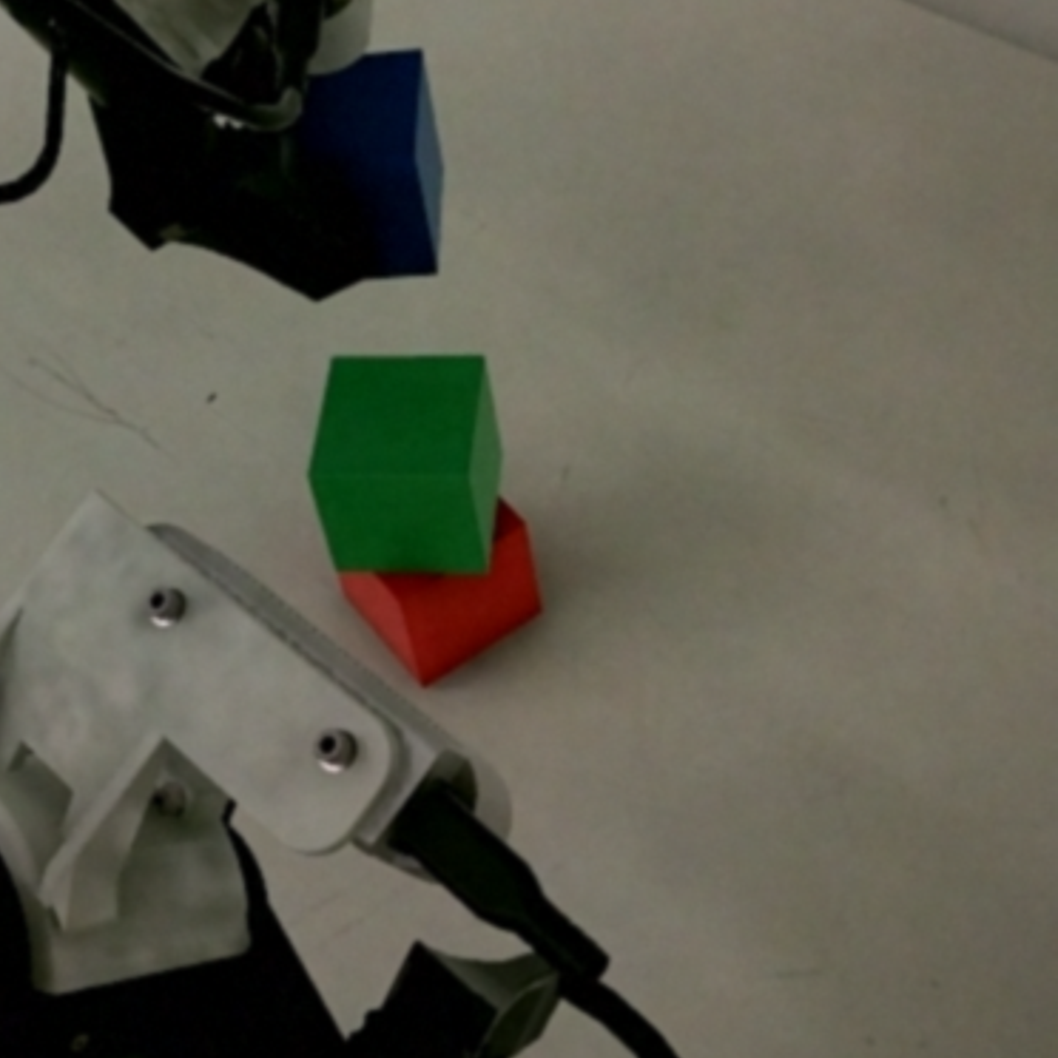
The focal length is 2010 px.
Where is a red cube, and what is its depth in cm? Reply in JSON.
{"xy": [405, 615], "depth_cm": 64.2}
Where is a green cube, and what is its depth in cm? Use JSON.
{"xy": [416, 447], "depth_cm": 61.3}
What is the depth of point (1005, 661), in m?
0.639
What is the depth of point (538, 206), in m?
0.820
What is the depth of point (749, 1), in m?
0.883
